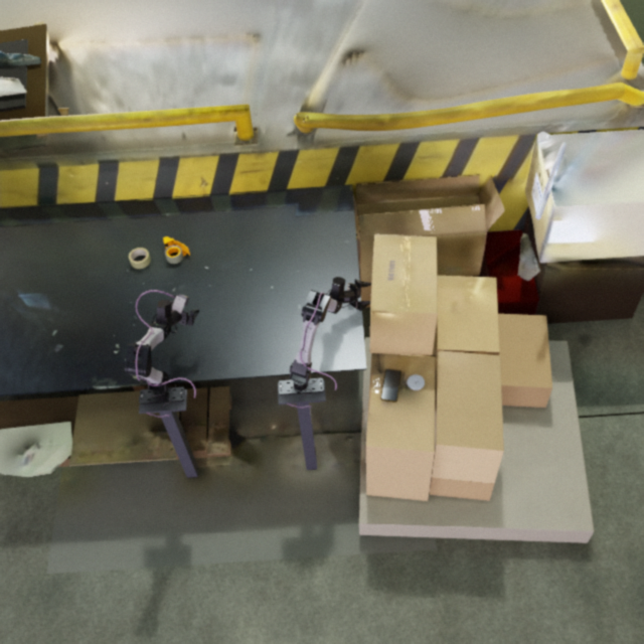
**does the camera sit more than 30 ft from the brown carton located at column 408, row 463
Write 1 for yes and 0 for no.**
0

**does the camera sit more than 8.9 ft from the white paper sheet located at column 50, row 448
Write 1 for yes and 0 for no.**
1

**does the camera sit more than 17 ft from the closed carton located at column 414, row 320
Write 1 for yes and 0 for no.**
0

